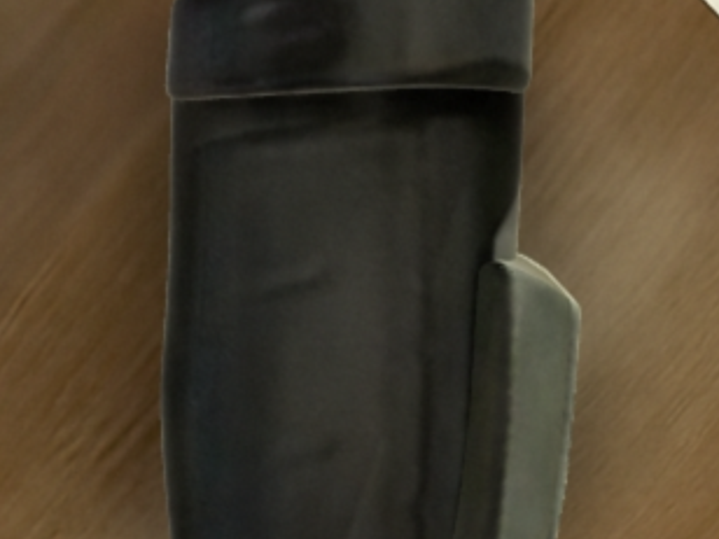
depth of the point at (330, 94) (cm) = 9
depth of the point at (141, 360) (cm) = 13
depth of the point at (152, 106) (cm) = 12
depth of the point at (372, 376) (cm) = 9
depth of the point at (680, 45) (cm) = 13
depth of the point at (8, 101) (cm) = 12
